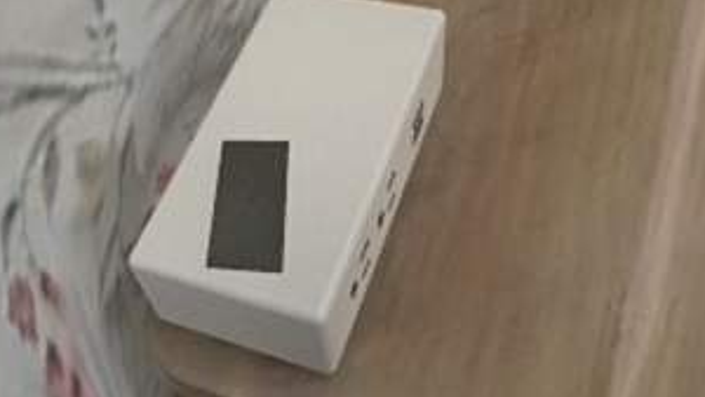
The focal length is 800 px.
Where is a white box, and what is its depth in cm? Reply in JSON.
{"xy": [269, 142], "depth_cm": 28.1}
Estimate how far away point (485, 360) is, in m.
0.277
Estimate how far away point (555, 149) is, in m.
0.319
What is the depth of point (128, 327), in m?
0.343
